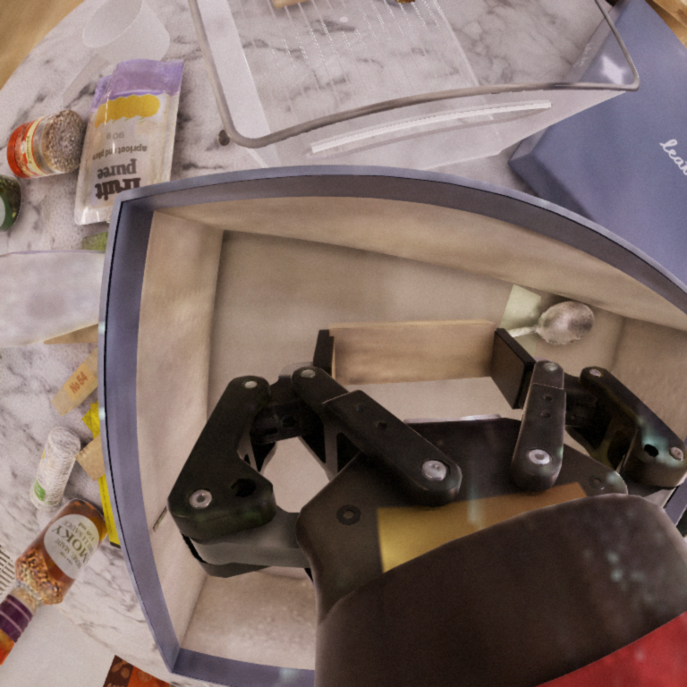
the small white tube at column 63, row 437 camera depth: 215 millimeters.
lens-to-spoon at column 562, row 317 distance: 215 millimeters.
the block at column 385, row 353 depth from viewpoint: 151 millimeters.
closer to viewer the spot at pixel column 285, row 136 vs the jar at column 65, row 129: The spot at pixel column 285, row 136.
depth of the spot at pixel column 208, row 655: 162 millimeters.
the red capped brown sauce bottle at column 38, row 583 depth from viewpoint: 148 millimeters.
distance from camera to the spot at pixel column 683, row 393: 155 millimeters.
